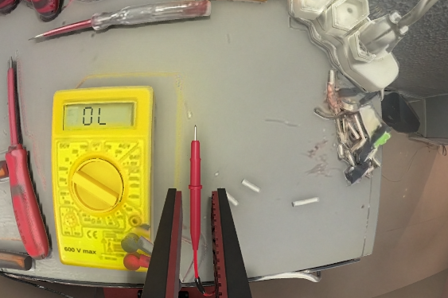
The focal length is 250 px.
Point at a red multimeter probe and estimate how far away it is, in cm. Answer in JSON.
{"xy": [195, 191], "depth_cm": 17.4}
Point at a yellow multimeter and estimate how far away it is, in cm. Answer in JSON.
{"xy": [118, 176], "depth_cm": 15.5}
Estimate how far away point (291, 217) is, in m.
0.187
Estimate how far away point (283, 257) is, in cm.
19.1
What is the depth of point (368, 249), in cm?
19.6
